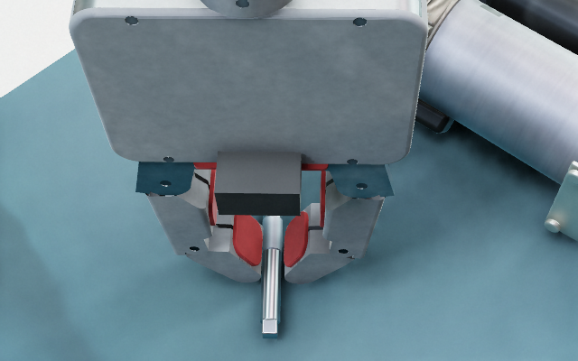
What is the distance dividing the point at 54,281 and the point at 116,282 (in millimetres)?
40

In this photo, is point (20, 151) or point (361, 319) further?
point (20, 151)

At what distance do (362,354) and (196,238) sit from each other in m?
0.13

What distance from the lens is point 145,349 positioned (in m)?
0.58

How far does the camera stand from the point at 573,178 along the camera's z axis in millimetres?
554

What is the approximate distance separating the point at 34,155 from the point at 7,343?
0.446ft

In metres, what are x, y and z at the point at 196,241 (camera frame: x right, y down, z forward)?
(-0.053, 0.035, 0.548)

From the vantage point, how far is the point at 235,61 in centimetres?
39.5

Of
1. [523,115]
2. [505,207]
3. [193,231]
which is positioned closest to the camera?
[193,231]

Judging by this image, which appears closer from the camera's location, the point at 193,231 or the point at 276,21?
the point at 276,21

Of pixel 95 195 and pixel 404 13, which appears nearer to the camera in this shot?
pixel 404 13

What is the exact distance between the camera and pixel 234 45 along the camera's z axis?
1.266 ft

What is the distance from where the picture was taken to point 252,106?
1.390 ft

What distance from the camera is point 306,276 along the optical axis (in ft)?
1.93

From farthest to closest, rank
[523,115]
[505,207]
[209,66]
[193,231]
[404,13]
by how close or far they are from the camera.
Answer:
[505,207]
[523,115]
[193,231]
[209,66]
[404,13]

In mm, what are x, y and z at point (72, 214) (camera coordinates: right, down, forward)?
(-144, 23, 633)

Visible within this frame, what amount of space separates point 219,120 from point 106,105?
51 millimetres

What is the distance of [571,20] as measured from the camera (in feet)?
2.05

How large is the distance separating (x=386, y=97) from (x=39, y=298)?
0.30 meters

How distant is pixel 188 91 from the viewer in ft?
1.36

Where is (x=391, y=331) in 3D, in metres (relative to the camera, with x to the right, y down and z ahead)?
(0.063, 0.093, 0.587)

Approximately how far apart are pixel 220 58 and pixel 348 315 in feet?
0.82

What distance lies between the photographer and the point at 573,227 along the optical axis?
0.60 m
